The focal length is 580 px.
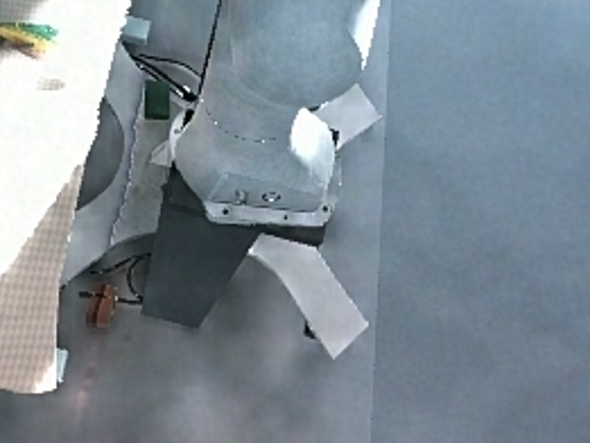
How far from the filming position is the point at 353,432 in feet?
4.485

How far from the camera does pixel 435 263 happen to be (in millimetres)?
1607

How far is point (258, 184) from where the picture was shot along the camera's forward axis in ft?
2.247

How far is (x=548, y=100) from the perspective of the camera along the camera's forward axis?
195.6 centimetres

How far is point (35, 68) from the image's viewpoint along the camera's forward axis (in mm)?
745

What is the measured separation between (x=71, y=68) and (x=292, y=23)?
0.490 metres

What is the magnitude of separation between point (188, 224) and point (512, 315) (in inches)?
43.61

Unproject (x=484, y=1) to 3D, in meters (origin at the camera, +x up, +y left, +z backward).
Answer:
(0.736, -0.618, -2.055)

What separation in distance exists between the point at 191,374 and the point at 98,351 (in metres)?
0.217

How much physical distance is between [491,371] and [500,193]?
522mm

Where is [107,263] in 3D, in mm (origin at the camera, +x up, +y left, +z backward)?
(-101, 456, -1342)

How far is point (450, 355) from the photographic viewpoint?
151.6 cm

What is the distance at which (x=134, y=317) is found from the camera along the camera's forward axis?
1.313m

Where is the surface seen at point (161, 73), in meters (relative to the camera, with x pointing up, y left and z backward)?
(0.397, 0.366, -1.530)

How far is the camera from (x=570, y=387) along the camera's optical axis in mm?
1582

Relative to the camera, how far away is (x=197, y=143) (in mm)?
670

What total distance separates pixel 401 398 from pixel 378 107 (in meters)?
0.829
